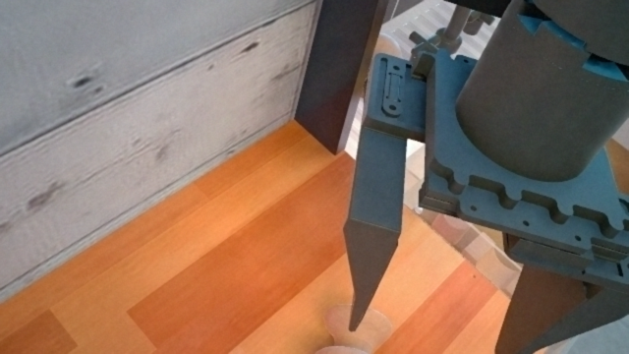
- Can you tell me which is farther away, the surface at (197, 329) or the surface at (482, 66)?
= surface at (197, 329)
- What is the depth value of the surface at (263, 303)? [cm] Round it. Number only.
= 37
- Has the surface at (592, 150) got more than 40 cm of space between it and the camera?
= No
- In this image, is the surface at (217, 315) over 20 cm away from the camera?
= Yes
- How far from the surface at (514, 182) is the surface at (592, 150)? [cm] Round it. Number only.
= 3
- The surface at (263, 303) and the surface at (197, 329): distance? [cm] Round it. Number only.
= 4
